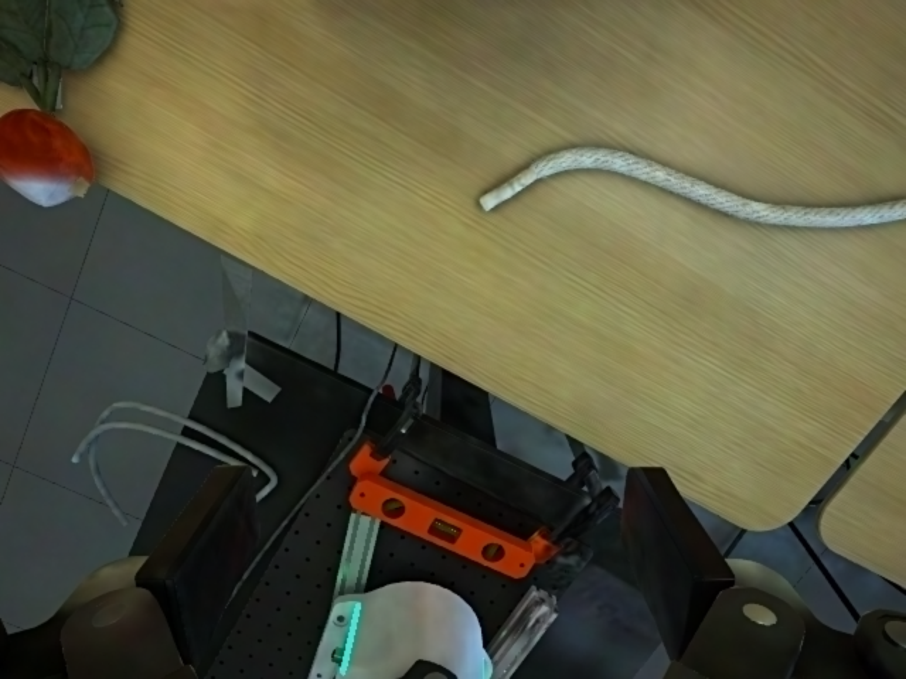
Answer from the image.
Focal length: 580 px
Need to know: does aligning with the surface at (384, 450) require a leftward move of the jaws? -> yes
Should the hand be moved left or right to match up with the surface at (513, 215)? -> right
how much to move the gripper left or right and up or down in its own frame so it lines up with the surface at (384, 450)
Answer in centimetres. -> left: 6.3 cm and down: 21.3 cm
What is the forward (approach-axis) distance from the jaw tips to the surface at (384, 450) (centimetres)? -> ~35.5 cm
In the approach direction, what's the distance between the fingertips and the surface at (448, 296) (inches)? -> ~17.2 in
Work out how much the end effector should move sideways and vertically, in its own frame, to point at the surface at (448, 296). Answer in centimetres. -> left: 0.2 cm and down: 8.3 cm
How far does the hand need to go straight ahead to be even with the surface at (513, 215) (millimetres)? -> ~442 mm
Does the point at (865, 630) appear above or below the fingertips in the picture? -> below
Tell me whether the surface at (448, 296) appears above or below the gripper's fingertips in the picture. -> above
